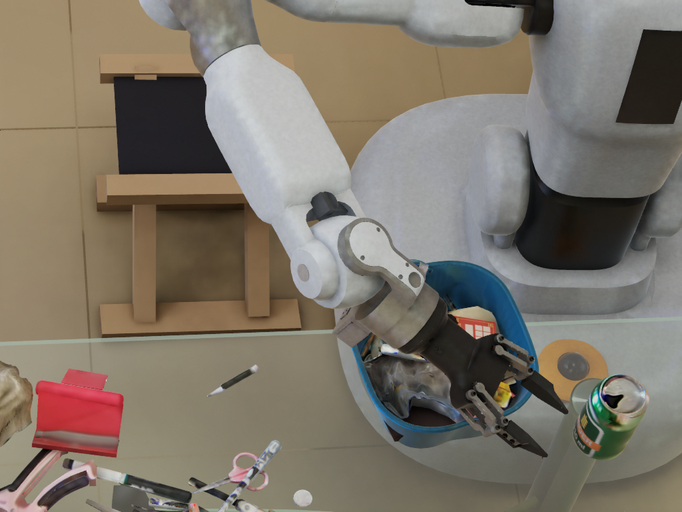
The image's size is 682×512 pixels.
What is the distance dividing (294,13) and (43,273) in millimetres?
873

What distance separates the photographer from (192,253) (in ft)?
9.88

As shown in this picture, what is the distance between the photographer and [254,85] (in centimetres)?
209.7

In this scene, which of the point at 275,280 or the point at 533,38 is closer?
the point at 533,38

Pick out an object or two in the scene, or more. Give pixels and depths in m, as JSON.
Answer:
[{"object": "green beer can", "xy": [611, 432], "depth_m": 2.341}, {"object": "red holder", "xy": [90, 408], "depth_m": 2.321}]

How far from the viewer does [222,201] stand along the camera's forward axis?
2788 millimetres

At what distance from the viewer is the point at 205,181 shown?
2.78 m

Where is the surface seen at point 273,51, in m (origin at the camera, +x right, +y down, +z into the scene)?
(-0.108, -0.327, 3.240)

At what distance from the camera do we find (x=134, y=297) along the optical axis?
2.90m

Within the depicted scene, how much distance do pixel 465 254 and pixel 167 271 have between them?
1.601ft

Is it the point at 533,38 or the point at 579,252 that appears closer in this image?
the point at 533,38

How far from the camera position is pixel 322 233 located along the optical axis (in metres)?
2.05

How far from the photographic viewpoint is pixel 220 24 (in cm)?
211.4

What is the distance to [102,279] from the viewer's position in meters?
2.96

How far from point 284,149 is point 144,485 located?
46.6 cm

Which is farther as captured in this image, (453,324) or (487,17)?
(487,17)

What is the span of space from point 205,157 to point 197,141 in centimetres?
3.0

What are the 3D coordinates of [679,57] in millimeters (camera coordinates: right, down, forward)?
(383, -224, 2291)
